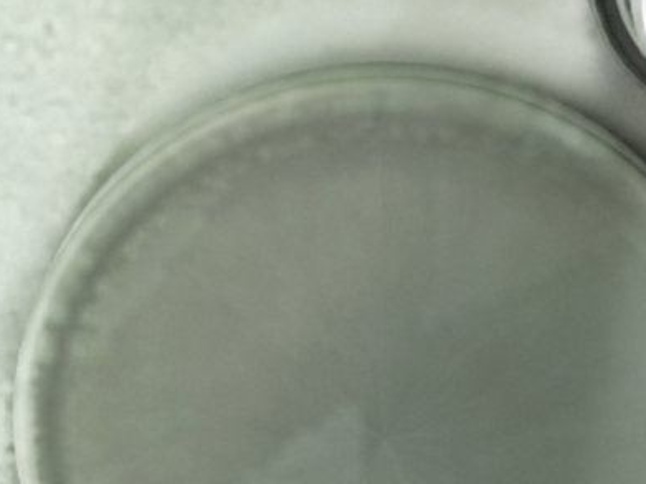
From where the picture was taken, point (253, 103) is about 0.107 m away.
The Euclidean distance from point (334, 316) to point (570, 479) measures 0.018 m.
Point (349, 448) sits 0.114 m from the camera.
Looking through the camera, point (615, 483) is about 0.114 m away.
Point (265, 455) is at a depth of 0.114 m.
